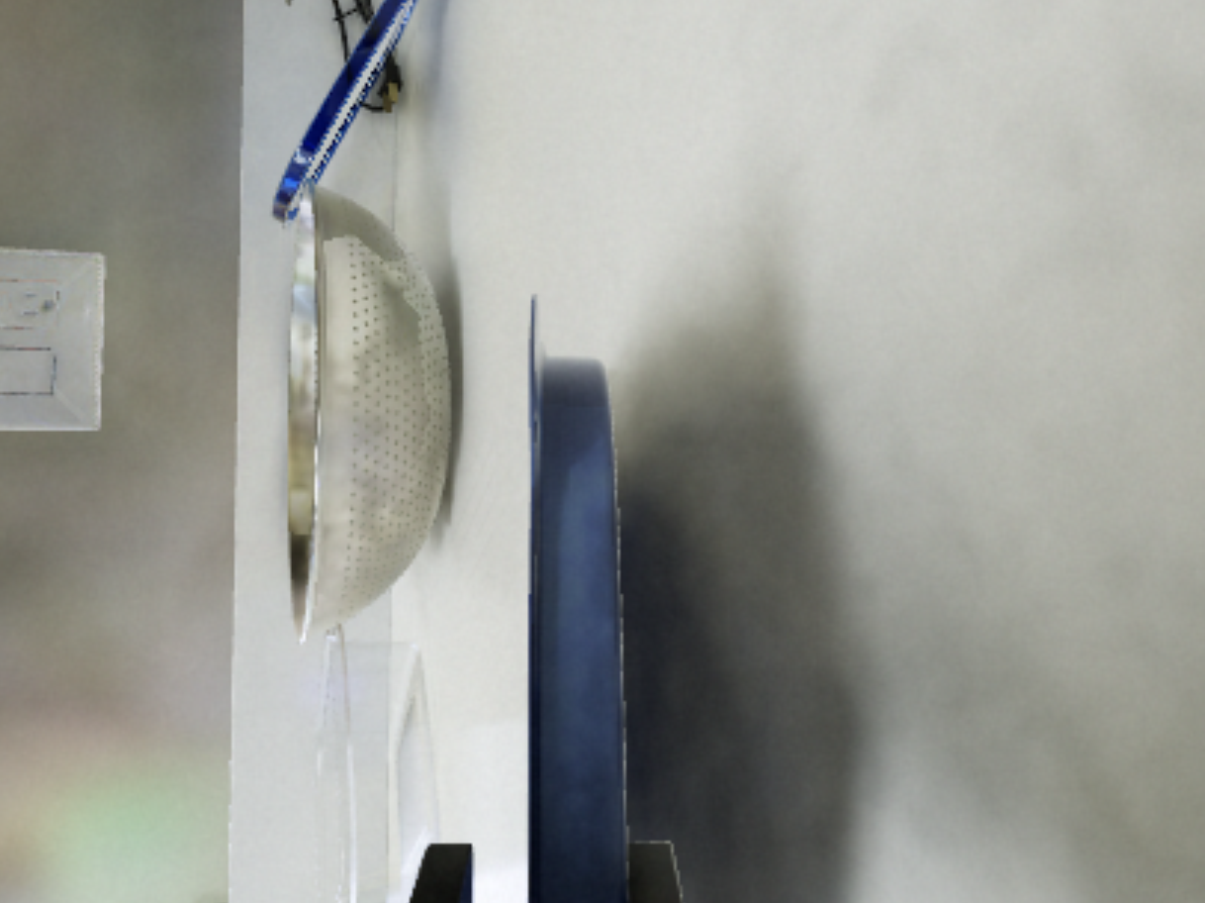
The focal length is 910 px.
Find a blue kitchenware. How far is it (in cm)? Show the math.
Pixel: (559, 613)
Edges: (529, 687), (623, 687)
Apparent size = 623 - 529 = 94 px
True size ~ 1.3 cm
Distance from the camera = focal length * true size / apparent size = 910 * 1.3 / 94 = 12.6 cm
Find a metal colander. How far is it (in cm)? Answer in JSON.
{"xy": [336, 458], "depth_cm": 41.8}
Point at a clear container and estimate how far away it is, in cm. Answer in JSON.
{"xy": [354, 791], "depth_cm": 49.0}
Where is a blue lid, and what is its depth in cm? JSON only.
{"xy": [390, 16], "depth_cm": 49.8}
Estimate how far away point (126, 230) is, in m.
0.645
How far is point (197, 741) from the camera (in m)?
0.651
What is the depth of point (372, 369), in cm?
43.2
